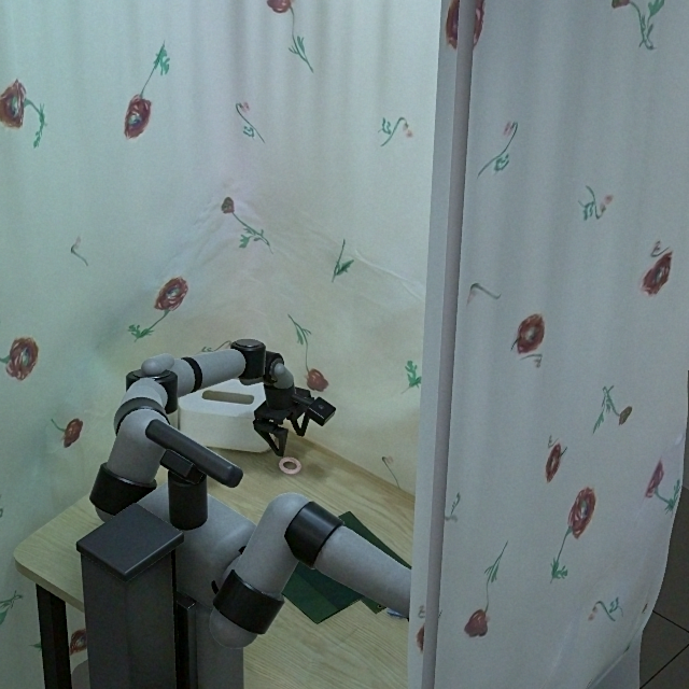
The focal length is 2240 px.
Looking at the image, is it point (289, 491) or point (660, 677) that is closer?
point (289, 491)

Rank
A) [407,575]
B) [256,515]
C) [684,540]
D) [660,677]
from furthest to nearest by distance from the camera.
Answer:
[684,540] → [660,677] → [256,515] → [407,575]

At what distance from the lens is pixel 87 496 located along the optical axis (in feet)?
13.72

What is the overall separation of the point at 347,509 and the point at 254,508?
172 mm

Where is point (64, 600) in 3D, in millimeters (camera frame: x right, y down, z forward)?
(-499, 455, 3996)

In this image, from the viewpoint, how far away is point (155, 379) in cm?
378.4

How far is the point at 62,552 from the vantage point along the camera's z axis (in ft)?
13.32

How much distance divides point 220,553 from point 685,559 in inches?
78.42

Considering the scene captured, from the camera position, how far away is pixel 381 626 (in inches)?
154.57

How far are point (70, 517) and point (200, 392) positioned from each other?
1.193 ft

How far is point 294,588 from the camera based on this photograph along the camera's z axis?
399.1cm

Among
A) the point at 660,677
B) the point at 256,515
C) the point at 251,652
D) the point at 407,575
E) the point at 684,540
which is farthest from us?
the point at 684,540

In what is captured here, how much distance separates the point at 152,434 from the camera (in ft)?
11.30

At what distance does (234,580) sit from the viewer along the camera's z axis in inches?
134.24

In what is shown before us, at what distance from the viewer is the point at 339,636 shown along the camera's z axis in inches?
153.67

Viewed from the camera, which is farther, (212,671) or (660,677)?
(660,677)

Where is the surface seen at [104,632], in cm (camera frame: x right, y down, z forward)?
(-36.8, 44.3, 345.3)

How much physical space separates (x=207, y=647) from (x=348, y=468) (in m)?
0.79

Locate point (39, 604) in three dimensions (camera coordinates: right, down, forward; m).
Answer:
(-0.561, 0.477, 4.123)

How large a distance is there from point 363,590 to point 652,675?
5.436 ft

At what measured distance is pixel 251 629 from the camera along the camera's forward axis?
11.171 ft

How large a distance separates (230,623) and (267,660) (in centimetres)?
46.4
